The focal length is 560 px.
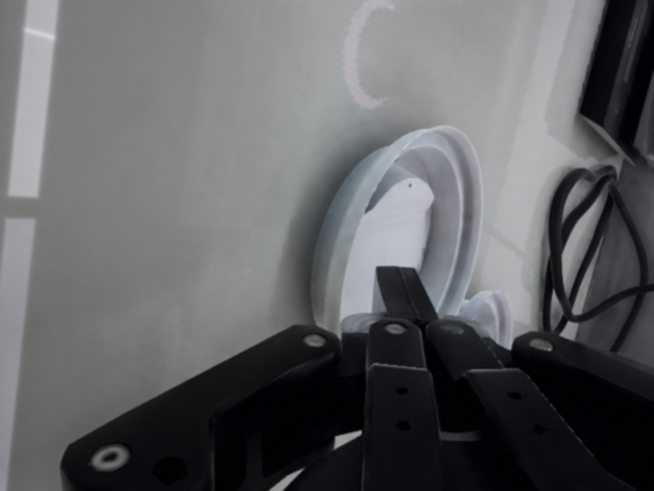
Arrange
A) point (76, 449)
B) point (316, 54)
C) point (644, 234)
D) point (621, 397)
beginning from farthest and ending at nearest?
1. point (644, 234)
2. point (316, 54)
3. point (621, 397)
4. point (76, 449)

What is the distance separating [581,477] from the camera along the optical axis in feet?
0.255

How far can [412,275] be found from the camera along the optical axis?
0.525 ft

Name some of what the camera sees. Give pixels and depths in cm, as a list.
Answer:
- black power cord (558, 238): 35.9 cm

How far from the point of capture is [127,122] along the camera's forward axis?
111 millimetres

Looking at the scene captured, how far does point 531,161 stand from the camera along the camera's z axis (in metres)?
0.309

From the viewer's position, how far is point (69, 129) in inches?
4.02

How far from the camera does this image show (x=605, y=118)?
0.341 meters

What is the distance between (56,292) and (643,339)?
1.714ft

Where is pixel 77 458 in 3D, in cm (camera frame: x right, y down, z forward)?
(-3.7, 3.1, 8.3)

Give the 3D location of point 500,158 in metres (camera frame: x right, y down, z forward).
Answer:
(0.083, -0.042, 0.271)

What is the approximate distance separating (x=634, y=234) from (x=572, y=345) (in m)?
0.417

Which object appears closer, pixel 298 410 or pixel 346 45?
pixel 298 410

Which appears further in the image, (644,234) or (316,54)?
(644,234)

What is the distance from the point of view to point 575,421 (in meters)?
0.121

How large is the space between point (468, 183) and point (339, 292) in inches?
3.37

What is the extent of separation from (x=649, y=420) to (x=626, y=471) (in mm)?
12

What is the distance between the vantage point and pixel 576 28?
0.314 m
